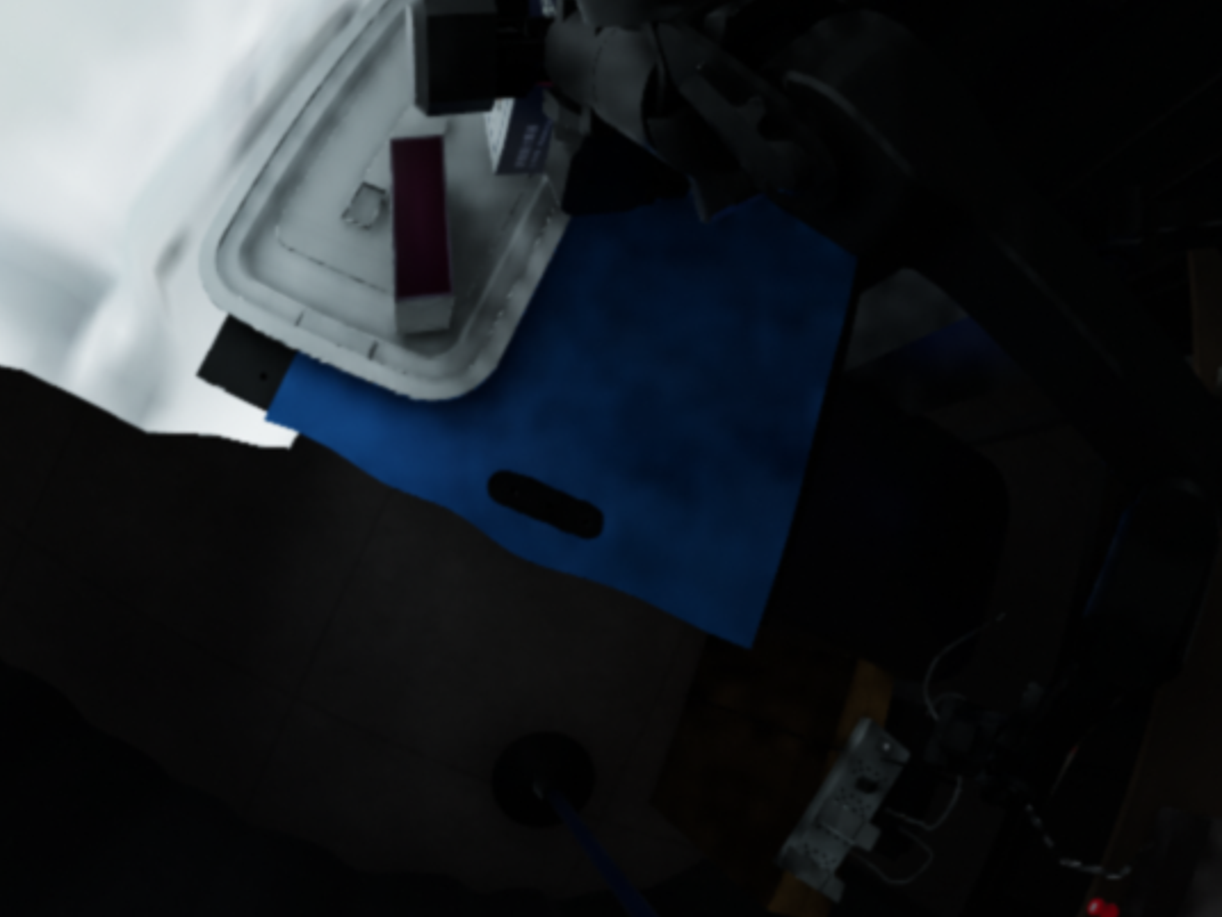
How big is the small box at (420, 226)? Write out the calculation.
Actual span ≈ 13.0 cm
Edges: (416, 137), (425, 330)
Apparent span = √((425 − 416)² + (330 − 137)²) = 193 px
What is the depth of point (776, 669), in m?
0.958
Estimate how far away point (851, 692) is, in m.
0.771
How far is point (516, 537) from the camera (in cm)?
45.7
